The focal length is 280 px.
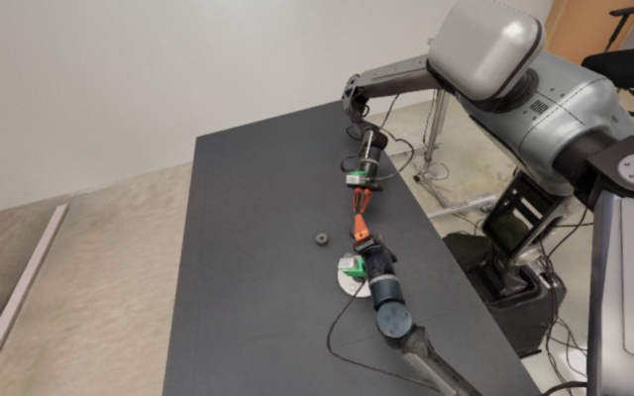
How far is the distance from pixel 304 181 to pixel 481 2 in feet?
2.75

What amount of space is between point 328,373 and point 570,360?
142.0 centimetres

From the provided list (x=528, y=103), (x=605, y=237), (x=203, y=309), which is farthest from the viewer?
(x=203, y=309)

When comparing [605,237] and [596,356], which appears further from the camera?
[605,237]

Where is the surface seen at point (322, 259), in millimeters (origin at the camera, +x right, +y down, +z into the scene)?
(18, 204, 917)

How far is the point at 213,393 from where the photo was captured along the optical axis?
0.71m

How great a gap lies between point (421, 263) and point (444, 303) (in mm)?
128

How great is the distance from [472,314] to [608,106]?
54.6 cm

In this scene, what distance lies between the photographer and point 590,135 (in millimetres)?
456

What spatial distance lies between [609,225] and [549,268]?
0.85 meters

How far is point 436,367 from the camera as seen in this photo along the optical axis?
0.41m

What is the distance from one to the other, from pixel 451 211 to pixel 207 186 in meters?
1.55

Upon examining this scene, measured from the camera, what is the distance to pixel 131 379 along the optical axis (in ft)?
5.24

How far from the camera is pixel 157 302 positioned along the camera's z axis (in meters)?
1.90

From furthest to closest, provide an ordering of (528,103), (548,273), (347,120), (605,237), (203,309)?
(347,120)
(548,273)
(203,309)
(528,103)
(605,237)

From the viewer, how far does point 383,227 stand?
96.7cm

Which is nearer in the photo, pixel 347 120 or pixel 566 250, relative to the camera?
pixel 347 120

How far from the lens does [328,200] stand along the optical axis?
3.569ft

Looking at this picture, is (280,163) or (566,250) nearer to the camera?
(280,163)

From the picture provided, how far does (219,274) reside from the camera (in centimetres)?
93.8

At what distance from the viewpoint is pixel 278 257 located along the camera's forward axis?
94.7cm

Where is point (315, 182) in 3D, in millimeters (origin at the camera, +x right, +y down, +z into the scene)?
(-6, -64, 1165)

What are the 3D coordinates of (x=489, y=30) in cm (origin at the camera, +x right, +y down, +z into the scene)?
(25.3, -24.5, 40.6)
